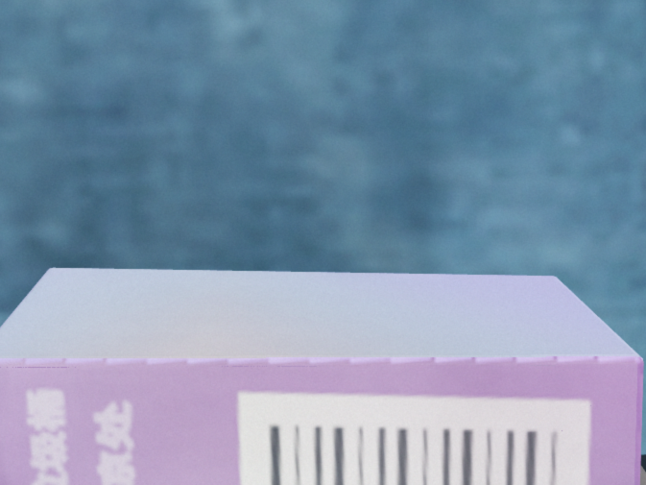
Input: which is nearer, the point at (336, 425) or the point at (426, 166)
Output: The point at (336, 425)
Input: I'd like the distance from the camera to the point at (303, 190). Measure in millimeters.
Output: About 213 mm
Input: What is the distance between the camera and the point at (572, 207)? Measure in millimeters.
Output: About 214 mm
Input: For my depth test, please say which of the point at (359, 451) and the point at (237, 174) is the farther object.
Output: The point at (237, 174)
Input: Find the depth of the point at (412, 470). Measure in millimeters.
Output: About 125 mm
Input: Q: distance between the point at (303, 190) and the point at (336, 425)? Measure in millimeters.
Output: About 94 mm
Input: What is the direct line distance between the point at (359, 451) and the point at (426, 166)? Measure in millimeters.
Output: About 95 mm
